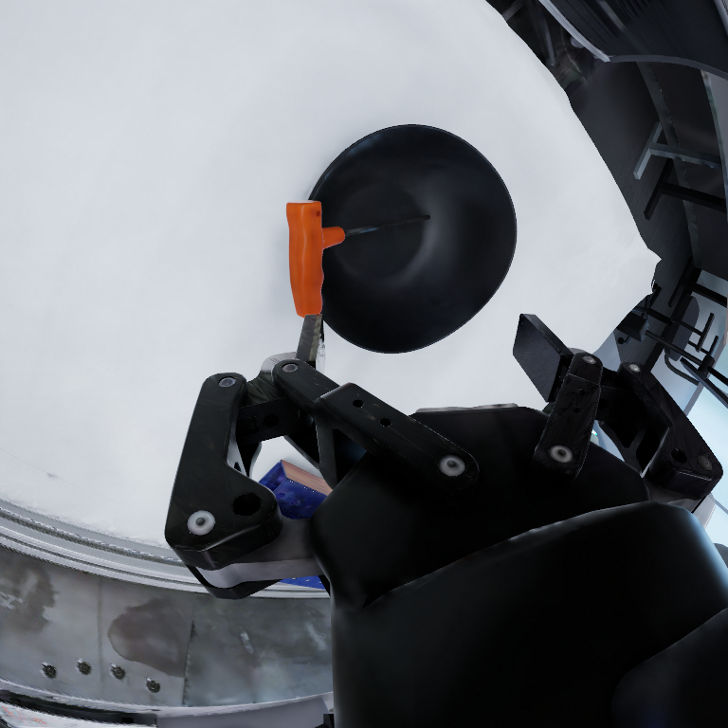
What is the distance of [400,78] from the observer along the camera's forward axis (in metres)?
0.235

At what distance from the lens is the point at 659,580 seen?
0.026m

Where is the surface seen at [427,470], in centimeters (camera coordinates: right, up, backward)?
(1.2, -2.1, -6.8)

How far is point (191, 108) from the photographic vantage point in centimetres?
19.2

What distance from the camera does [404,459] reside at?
0.071 m

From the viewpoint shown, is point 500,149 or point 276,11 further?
point 500,149

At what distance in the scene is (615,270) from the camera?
0.416 meters

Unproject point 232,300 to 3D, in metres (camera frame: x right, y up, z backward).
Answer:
(-0.105, 0.051, -0.277)

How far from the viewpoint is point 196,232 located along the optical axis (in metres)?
0.240

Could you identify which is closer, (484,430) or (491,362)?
(484,430)

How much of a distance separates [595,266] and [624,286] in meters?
0.069

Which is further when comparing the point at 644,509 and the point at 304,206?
the point at 304,206

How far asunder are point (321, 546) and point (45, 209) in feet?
0.955

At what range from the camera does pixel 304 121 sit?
230 millimetres

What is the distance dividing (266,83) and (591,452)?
0.945 ft

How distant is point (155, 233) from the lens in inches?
8.91

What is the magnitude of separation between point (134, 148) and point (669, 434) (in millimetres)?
321
